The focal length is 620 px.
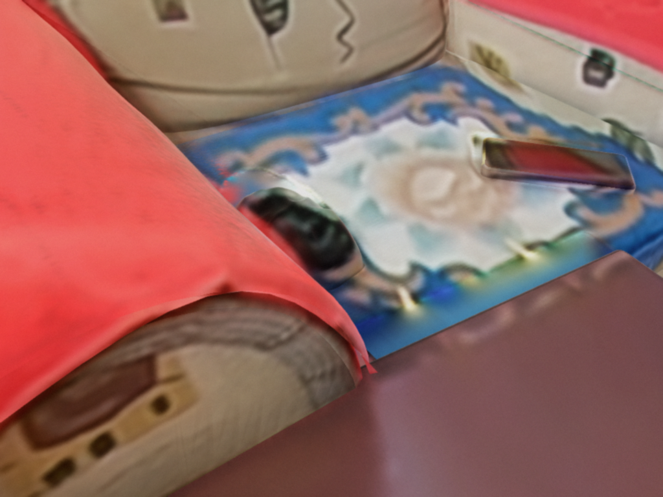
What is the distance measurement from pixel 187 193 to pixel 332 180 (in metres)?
0.332

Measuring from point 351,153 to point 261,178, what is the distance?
0.381 feet

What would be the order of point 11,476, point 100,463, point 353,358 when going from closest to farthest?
point 11,476 < point 100,463 < point 353,358

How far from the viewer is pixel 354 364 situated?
40.5 centimetres

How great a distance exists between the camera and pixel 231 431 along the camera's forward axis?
357 mm

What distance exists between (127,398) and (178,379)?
26 mm

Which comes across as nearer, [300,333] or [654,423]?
[300,333]

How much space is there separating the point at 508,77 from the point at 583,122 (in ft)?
0.588

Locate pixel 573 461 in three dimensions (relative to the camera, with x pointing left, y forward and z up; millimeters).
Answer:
(-150, 383, -132)

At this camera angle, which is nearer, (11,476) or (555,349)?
(11,476)

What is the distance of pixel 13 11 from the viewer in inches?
22.82

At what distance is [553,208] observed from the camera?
647 millimetres

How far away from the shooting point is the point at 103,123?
40.0 cm

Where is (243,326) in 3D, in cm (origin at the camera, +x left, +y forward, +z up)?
(4.5, 31.4, -4.0)

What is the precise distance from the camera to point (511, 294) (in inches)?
21.38

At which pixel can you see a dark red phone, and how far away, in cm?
(507, 167), 68.5 cm

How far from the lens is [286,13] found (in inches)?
32.03

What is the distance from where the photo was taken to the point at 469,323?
0.469m
